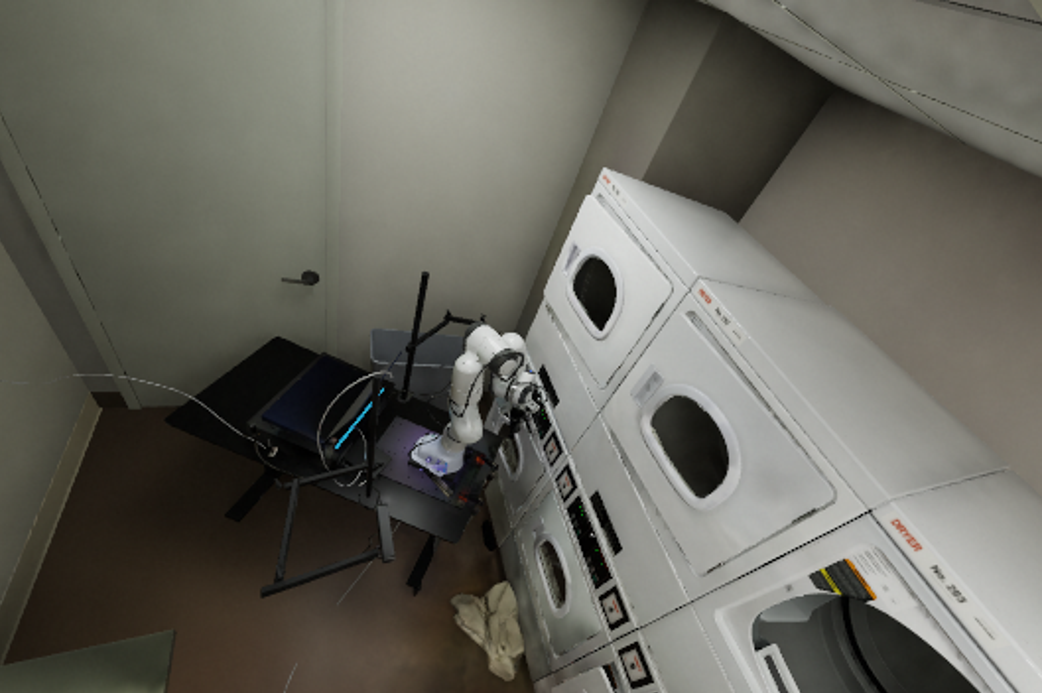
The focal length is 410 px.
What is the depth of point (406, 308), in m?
2.34
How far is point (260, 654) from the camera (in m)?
1.79
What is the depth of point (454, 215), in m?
2.02
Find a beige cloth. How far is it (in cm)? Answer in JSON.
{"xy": [503, 650], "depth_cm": 203.6}
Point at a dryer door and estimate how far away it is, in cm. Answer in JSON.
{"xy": [700, 430], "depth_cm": 109.7}
